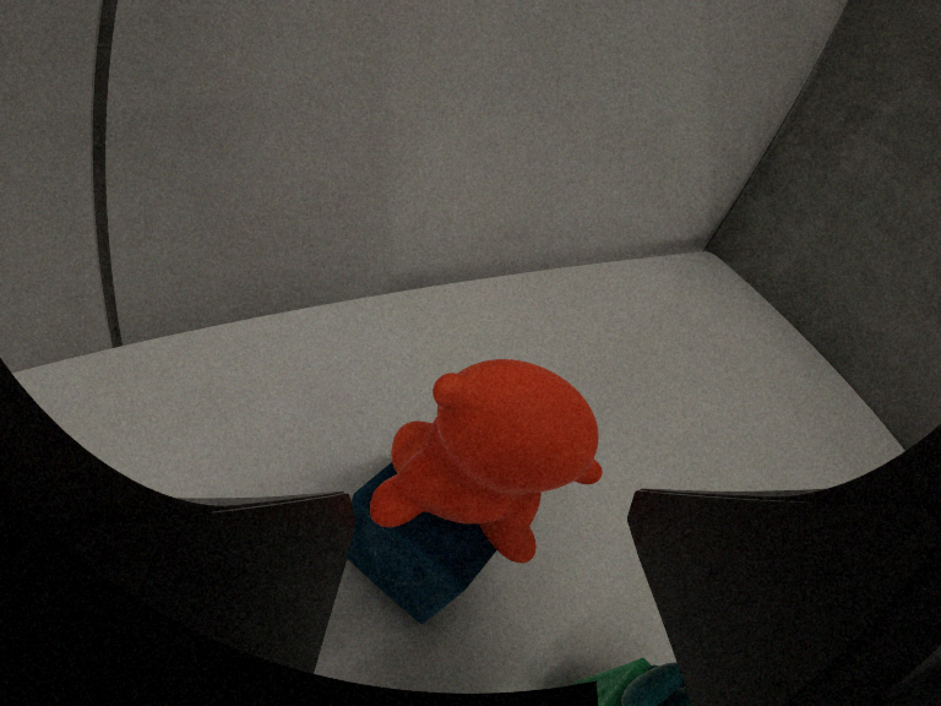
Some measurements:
Question: What would it take, sideways and vertically, for the arm to point at the orange toy at pixel (520, 430)? Answer in a sentence.
Answer: Translate 7 millimeters right and 16 millimeters up.

Question: What's the planar correction from the current tool axis to the point at (395, 517)? Tell me briefly.
Answer: 32 millimeters left and 34 millimeters down.

Question: Would the point at (585, 348) remain out ahead of the end effector after it moves 200 millimeters forward?
Answer: Yes

Question: If I wanted my jaws lined up with the point at (585, 348), how far would I slide sideways? Tell me briefly.
Answer: About 91 millimeters right.

Question: what in-plane offset gets the end effector aligned with the point at (539, 85) in the wrist cam view
Answer in a sentence.
Answer: I'd say 41 millimeters right and 114 millimeters up.

